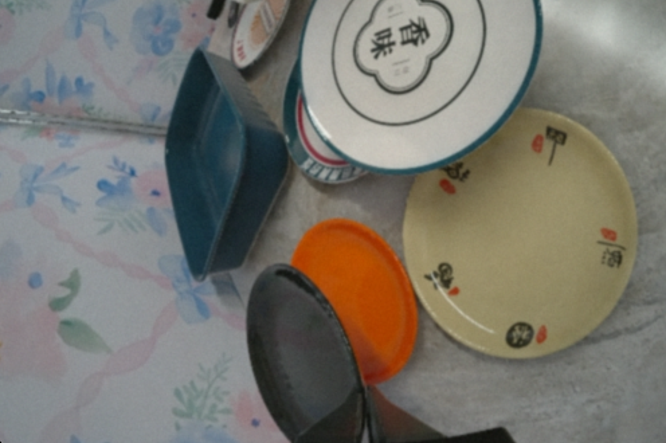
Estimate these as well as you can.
Operator: How far does the arm still need to advance before the fingertips are even with the white plate at pixel 439,54 in cm? Format: JSON
Robot: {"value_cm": 1.0}
Operator: For the next grasp on the yellow plate at pixel 533,188, shift left or shift right? Format: JSON
Robot: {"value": "right"}
Operator: sideways offset the white plate at pixel 439,54 vs gripper
Answer in cm. Format: JSON Positive means right.
Robot: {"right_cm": 4.6}
Operator: For the yellow plate at pixel 533,188, give the up-or-down offset from the gripper's boresight in the wrist image. Answer in cm. Format: JSON Positive means up.
Robot: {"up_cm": 11.7}
Operator: What is the vertical displacement of the white plate at pixel 439,54 from the gripper axis in the gripper's own frame in cm? Format: JSON Count up as positive.
Robot: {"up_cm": 19.6}
